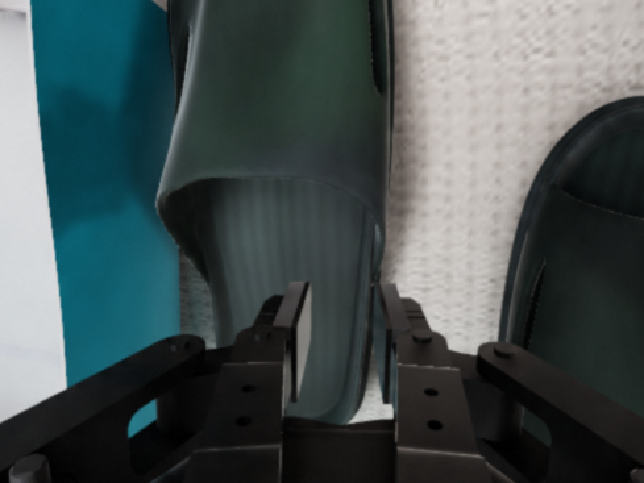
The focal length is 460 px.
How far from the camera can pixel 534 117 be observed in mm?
215

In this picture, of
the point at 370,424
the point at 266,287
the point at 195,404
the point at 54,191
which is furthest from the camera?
the point at 266,287

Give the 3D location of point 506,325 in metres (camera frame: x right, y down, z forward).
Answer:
(0.093, 0.042, 0.231)

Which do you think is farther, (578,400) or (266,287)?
(266,287)

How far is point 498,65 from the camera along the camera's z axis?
21.3 cm

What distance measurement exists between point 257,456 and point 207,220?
203mm

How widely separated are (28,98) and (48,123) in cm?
13.6

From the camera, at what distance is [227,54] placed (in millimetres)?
179

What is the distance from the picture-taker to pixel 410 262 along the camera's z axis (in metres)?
0.249

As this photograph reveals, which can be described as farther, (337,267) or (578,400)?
(337,267)

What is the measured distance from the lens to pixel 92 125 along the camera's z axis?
7.66 inches

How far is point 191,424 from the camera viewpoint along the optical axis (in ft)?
0.360

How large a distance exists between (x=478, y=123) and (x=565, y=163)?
4.6 cm

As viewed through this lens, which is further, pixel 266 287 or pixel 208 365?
pixel 266 287

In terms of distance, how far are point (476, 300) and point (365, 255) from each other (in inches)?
2.76

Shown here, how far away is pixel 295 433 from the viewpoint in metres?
0.082

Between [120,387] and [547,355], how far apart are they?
16.5 centimetres

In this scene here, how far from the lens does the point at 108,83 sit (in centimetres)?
20.0

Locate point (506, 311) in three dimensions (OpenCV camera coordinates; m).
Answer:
(0.093, 0.035, 0.230)

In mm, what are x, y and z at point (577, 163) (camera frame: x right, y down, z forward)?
(116, -35, 202)

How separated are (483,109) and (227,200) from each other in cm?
14.2

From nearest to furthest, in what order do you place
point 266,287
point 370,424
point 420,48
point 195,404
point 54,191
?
point 370,424 < point 195,404 < point 54,191 < point 420,48 < point 266,287

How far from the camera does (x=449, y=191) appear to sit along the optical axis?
234 mm
